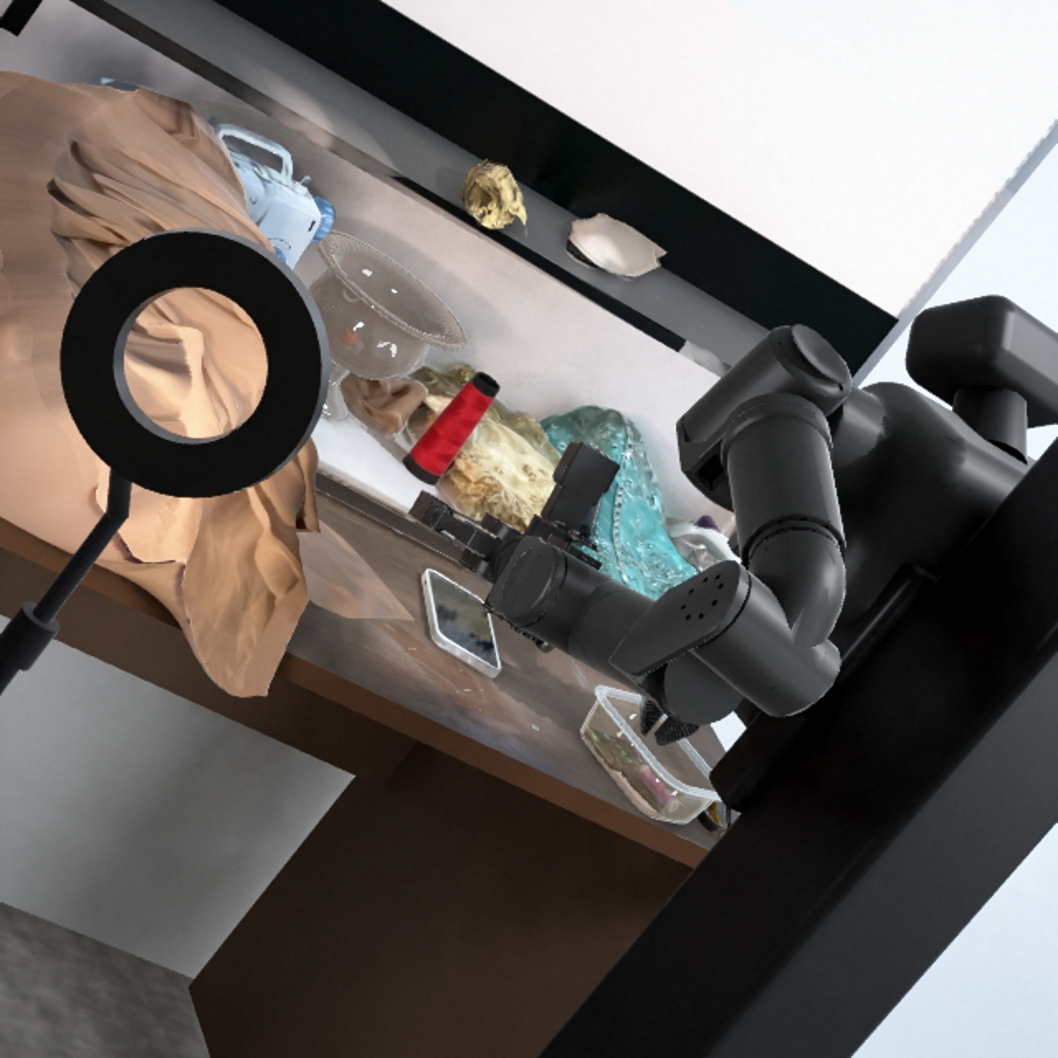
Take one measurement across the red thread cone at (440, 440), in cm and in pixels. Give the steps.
True span: about 13.3 cm
Edge pixels: (415, 477), (486, 373)
Span in pixels = sqrt((486 - 415)^2 + (477 - 373)^2) = 126 px
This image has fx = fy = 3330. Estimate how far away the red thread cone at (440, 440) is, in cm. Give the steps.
Depth = focal length * true span / span in pixels = 3330 * 13.3 / 126 = 351.5 cm
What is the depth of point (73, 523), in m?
2.866
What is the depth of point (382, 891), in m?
3.899
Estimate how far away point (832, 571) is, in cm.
260.9
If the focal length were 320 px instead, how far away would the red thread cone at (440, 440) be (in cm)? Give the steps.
Depth = focal length * true span / span in pixels = 320 * 13.3 / 126 = 33.8 cm
